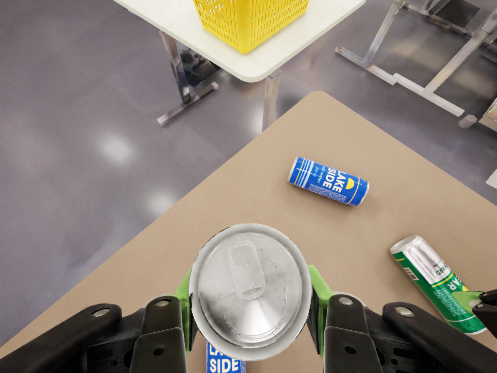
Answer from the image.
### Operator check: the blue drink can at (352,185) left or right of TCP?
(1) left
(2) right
2

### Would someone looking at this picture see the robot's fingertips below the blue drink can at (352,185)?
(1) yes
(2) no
1

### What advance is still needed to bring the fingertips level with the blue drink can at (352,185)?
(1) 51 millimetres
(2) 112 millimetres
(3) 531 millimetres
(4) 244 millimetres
4

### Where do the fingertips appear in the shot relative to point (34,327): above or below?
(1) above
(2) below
1

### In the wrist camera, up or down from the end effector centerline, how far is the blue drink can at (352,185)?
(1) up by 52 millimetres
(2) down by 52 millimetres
1

